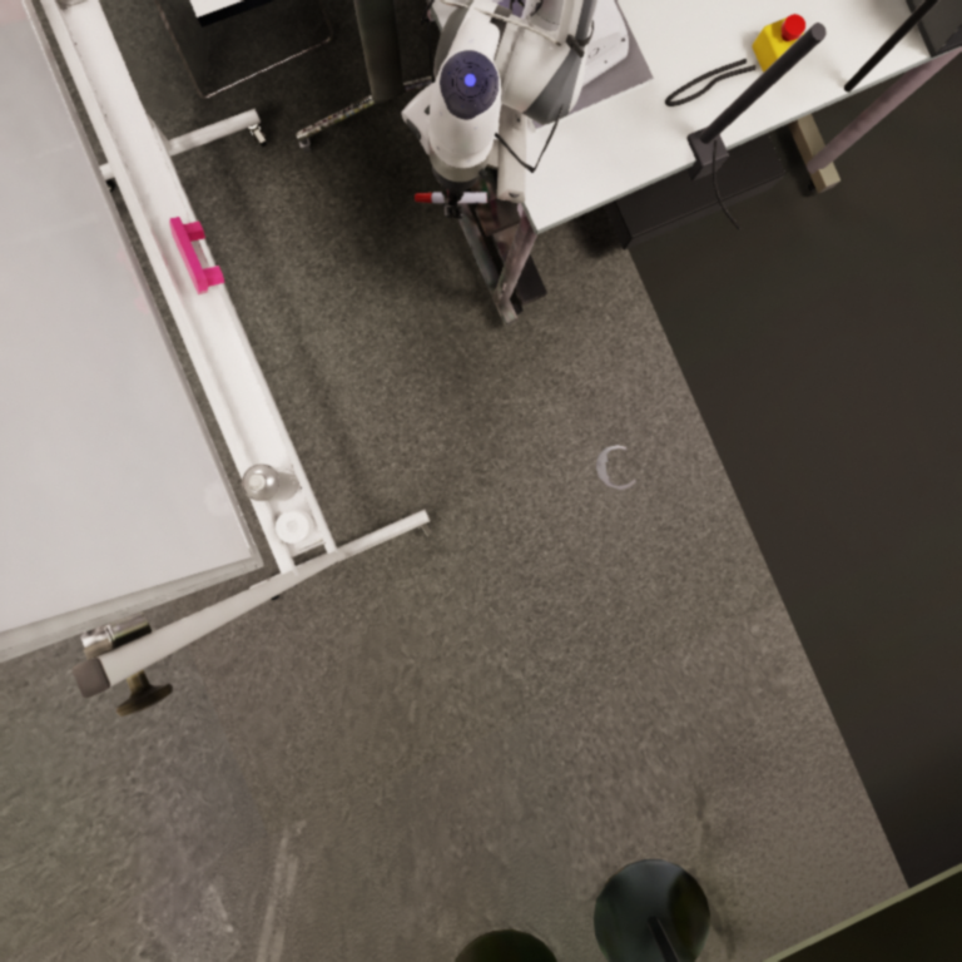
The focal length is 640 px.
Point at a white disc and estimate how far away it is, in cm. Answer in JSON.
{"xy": [292, 520], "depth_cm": 123.7}
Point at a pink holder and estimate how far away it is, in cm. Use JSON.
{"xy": [184, 232], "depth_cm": 122.6}
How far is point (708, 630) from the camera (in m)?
1.979
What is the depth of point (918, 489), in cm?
202.6
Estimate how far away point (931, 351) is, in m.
2.043
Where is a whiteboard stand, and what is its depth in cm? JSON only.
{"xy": [75, 436], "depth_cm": 69.3}
